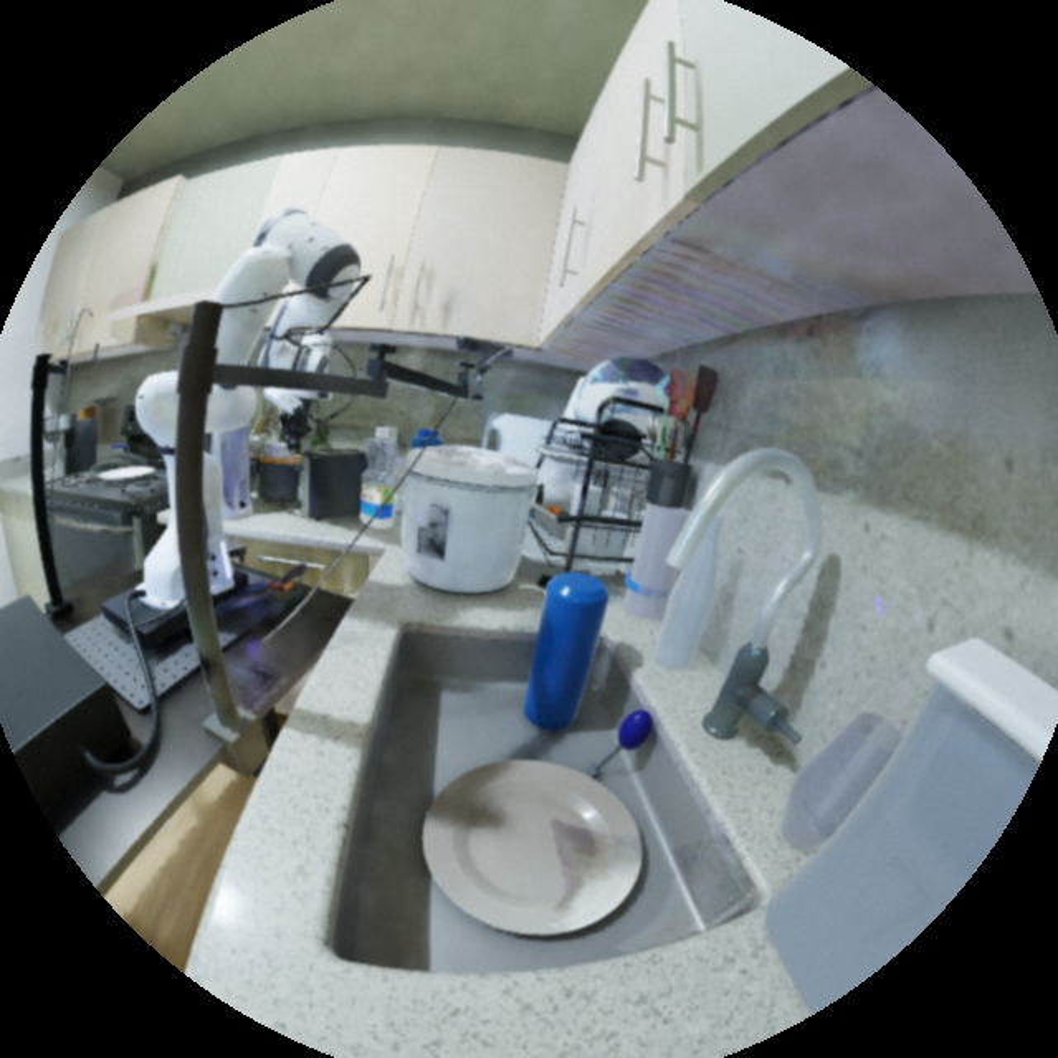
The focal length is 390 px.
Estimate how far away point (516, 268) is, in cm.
106.0
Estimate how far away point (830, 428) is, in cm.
38.9
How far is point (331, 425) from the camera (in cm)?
135.6
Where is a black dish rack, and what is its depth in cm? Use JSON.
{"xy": [531, 546], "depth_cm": 96.4}
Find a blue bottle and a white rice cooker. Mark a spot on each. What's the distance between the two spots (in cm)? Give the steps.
Blue bottle: pixel (566, 662), depth ≈ 53.1 cm
White rice cooker: pixel (457, 536), depth ≈ 67.4 cm
Difference across the image ≈ 25.2 cm
Depth difference = 67.4 − 53.1 = 14.3 cm
Distance = √(difference across the image² + depth difference²) = √(25.2² + 14.3²) = 29.0 cm
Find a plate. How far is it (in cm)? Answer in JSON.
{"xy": [531, 853], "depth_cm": 34.3}
